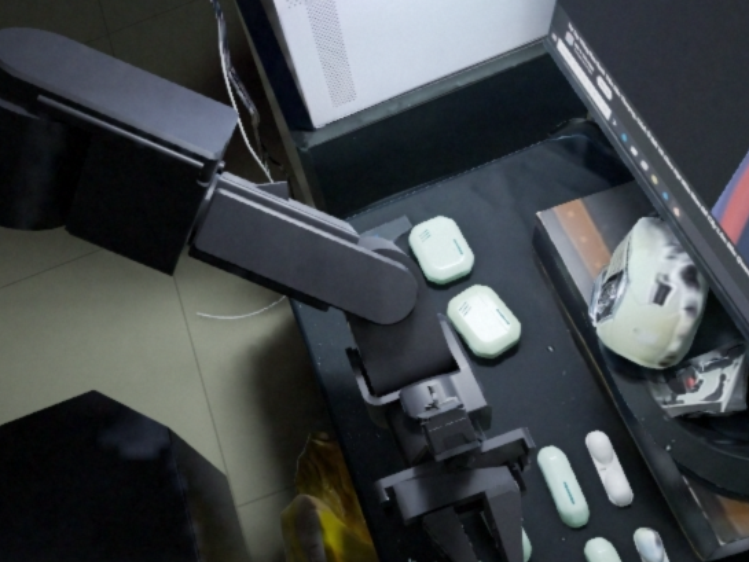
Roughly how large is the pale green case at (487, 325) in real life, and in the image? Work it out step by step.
Actual size: about 5.9 cm
Endpoints: (461, 292), (506, 350)
Size in pixels = sqrt((506 - 461)^2 + (350 - 292)^2) = 73 px
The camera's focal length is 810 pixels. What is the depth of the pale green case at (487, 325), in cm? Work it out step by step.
Distance = focal length * actual size / size in pixels = 810 * 5.9 / 73 = 65.5 cm
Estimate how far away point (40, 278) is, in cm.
113.4
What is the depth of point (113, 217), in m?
0.52
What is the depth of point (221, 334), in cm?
103.1
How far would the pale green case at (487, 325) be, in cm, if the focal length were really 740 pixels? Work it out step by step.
Distance = focal length * actual size / size in pixels = 740 * 5.9 / 73 = 59.8 cm
